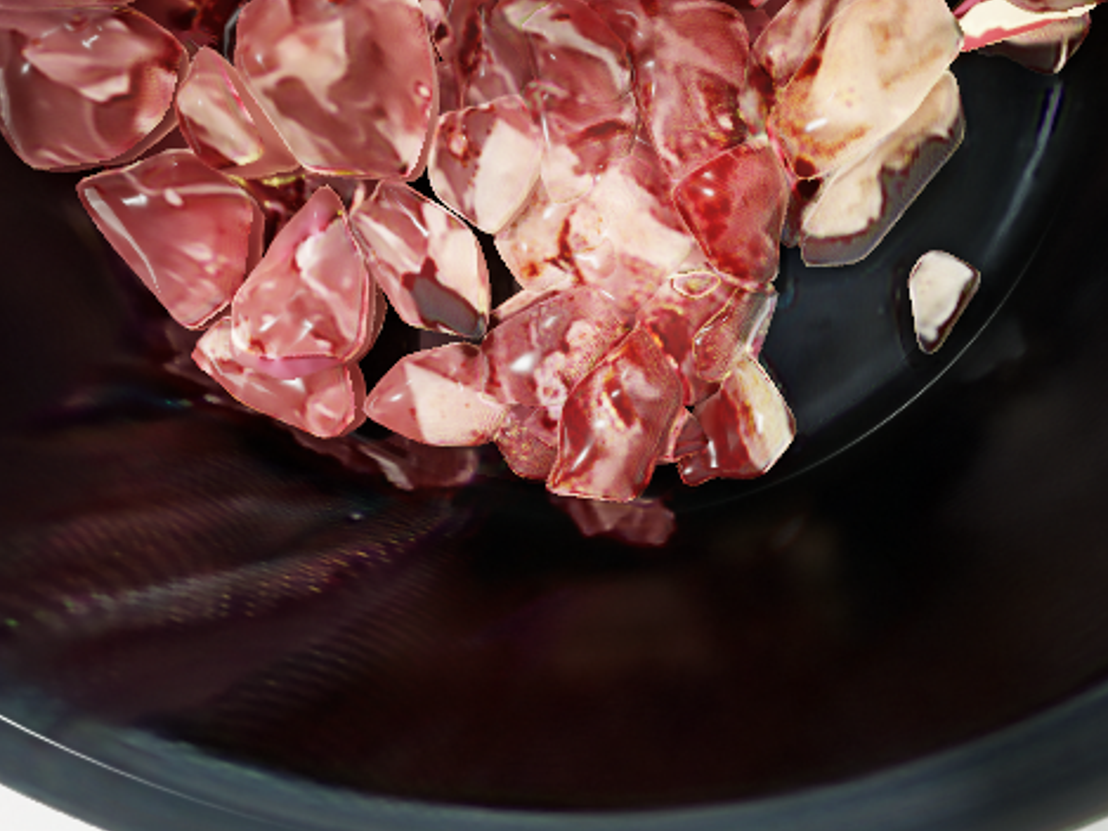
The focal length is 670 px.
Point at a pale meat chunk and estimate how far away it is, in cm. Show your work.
Position in the image: (856, 100)
Endpoints: (819, 37), (904, 122)
Size in the image = sqrt((904 - 819)^2 + (122 - 37)^2) = 120 px
Physical size ≈ 3.2 cm
Distance from the camera = focal length * physical size / size in the image = 670 * 3.2 / 120 = 17.9 cm
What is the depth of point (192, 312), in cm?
18.4
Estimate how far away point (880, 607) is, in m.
0.155
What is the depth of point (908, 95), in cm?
17.3
